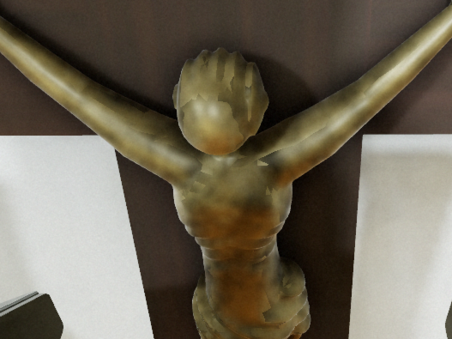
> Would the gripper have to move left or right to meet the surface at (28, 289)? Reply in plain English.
Hmm, left.
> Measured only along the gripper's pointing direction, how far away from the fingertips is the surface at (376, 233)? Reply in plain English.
Roughly 2.9 cm.
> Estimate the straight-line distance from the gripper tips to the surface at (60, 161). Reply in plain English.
About 5.2 cm.
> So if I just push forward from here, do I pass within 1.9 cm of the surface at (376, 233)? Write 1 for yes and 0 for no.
0
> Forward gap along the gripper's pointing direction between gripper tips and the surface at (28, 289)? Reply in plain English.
Estimated 3.1 cm.
